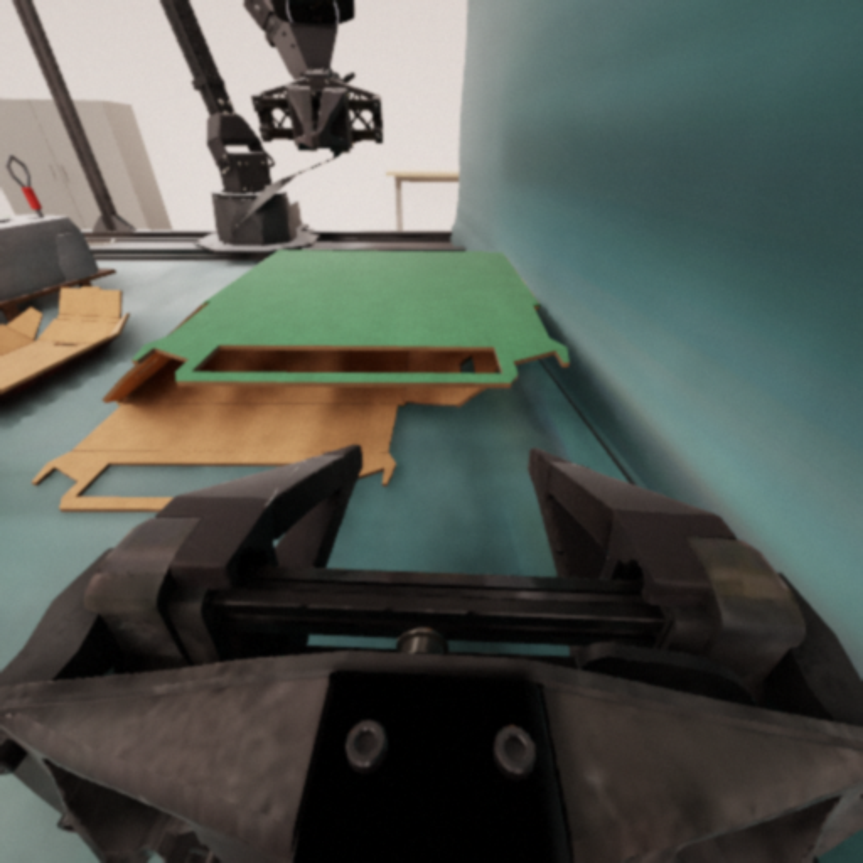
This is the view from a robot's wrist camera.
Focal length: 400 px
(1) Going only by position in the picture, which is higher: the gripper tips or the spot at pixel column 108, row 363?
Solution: the spot at pixel column 108, row 363
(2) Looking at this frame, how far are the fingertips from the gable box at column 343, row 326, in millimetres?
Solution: 111 mm
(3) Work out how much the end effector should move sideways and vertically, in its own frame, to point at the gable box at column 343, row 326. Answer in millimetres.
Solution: 59 mm to the left / 29 mm up
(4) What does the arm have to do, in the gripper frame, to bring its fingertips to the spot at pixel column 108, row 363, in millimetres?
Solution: 312 mm to the left / 40 mm down / 204 mm forward
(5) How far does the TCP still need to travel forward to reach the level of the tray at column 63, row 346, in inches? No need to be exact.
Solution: 9 in
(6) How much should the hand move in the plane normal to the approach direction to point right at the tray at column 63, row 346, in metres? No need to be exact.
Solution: 0.38 m to the left / 0.03 m down
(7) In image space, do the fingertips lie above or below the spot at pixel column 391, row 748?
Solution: above
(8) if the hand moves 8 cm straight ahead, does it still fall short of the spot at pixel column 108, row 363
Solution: yep
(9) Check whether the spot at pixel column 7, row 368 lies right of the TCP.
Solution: nope
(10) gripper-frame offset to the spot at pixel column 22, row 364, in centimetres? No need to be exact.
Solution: 38 cm to the left / 4 cm down / 19 cm forward
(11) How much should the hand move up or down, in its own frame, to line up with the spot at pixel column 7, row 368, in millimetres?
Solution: 38 mm down
